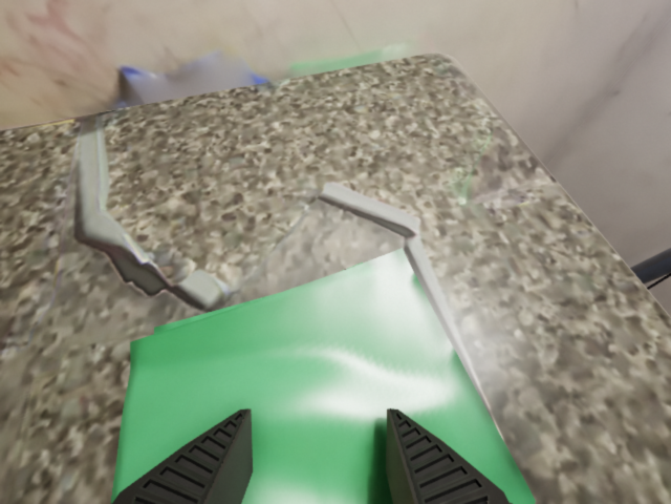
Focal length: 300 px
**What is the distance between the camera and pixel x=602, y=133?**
471 millimetres

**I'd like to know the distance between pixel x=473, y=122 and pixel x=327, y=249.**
182 millimetres

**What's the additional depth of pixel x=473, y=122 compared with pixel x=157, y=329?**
109 millimetres

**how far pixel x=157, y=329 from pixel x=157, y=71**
237 millimetres

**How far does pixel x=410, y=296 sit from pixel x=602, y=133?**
538 millimetres

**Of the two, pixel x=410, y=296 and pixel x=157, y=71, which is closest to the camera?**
pixel x=410, y=296

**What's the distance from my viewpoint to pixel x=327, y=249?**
207 millimetres

